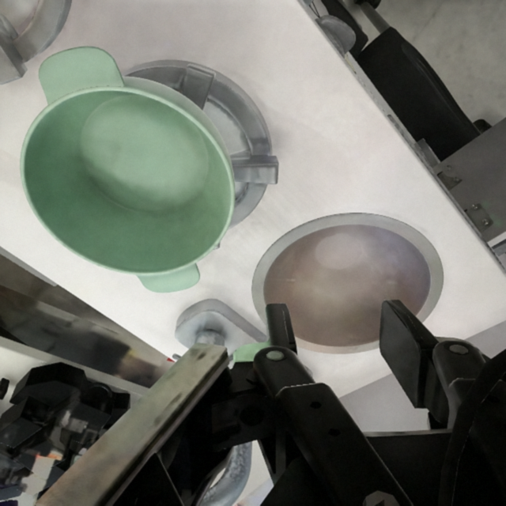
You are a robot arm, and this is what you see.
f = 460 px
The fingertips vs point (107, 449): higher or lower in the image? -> higher
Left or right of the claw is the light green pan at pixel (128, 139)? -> left
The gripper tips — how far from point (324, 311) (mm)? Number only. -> 299
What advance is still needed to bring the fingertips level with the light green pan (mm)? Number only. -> 140
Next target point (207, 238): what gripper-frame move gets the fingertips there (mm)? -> 55 to the left / 0 up / 126 forward
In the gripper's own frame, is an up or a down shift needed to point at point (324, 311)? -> down
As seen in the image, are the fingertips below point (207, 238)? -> yes
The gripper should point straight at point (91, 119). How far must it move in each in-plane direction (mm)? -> 124 to the left / 72 up
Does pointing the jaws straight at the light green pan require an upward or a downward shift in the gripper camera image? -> up
